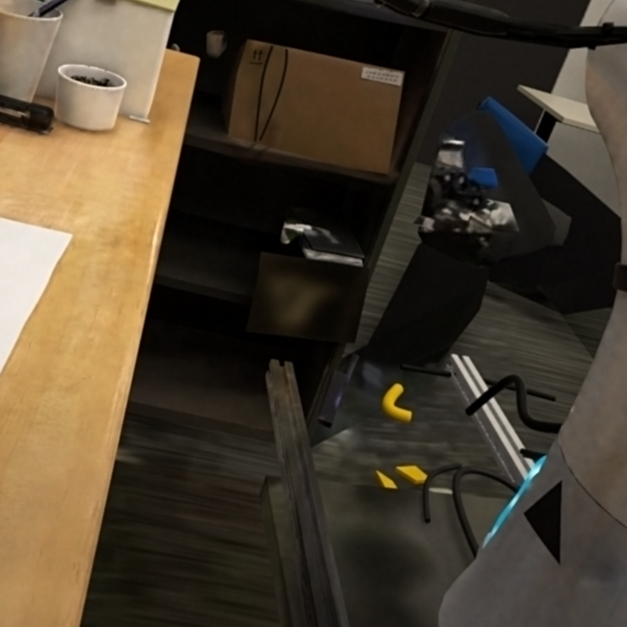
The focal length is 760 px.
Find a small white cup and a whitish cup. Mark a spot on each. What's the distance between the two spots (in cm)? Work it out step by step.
Small white cup: pixel (93, 95), depth ≈ 88.3 cm
Whitish cup: pixel (17, 68), depth ≈ 87.4 cm
Difference in the image plane ≈ 9.0 cm
Depth difference = 88.3 - 87.4 = 0.9 cm
Straight-line distance = sqrt(difference in the image plane^2 + depth difference^2) = sqrt(9.0^2 + 0.9^2) = 9.0 cm
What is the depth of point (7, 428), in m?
0.441
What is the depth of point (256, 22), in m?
2.082
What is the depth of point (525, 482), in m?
0.473
